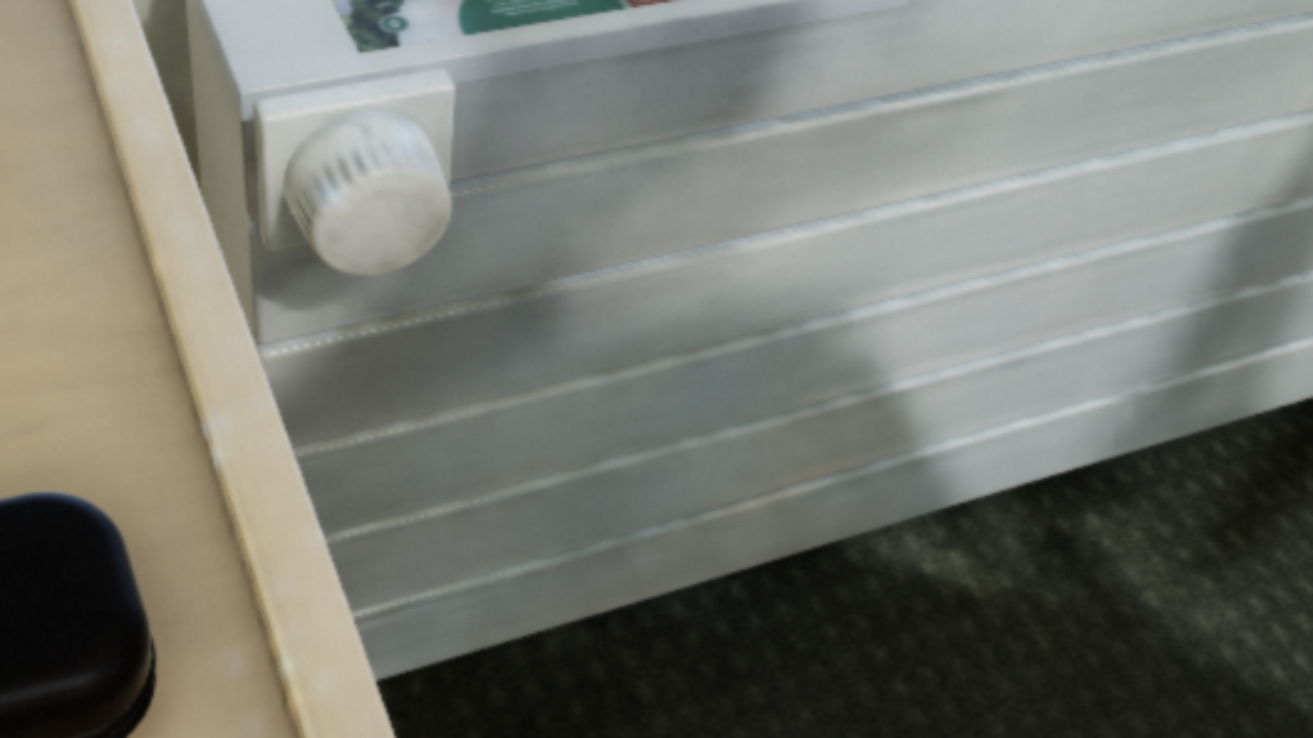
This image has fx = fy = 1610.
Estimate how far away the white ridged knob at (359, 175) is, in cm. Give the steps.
True size: about 6.6 cm
Opposite edges: (332, 121), (405, 267)
Apparent size = sqrt((405 - 332)^2 + (267 - 121)^2) = 163 px
Depth = focal length * true size / apparent size = 1610 * 6.6 / 163 = 65.2 cm
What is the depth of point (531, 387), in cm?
80.3
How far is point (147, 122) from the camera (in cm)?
46.0
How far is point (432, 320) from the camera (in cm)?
74.3
